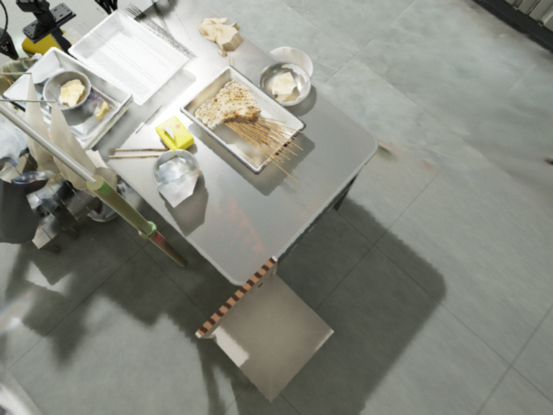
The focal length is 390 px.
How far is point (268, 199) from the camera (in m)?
1.388
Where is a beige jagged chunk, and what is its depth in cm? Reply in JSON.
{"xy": [215, 31], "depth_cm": 158.1}
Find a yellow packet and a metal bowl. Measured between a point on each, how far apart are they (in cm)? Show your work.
Yellow packet: at (179, 139), depth ≈ 141.3 cm
Metal bowl: at (181, 181), depth ≈ 134.0 cm
Gap in the image plane ≈ 16.2 cm
Depth gap = 141.3 − 134.0 = 7.3 cm
Distance = √(gap in the image plane² + depth gap²) = √(16.2² + 7.3²) = 17.8 cm
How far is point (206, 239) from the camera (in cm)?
133.6
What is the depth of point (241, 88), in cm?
147.4
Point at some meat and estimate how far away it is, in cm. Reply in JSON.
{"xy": [214, 108], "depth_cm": 142.8}
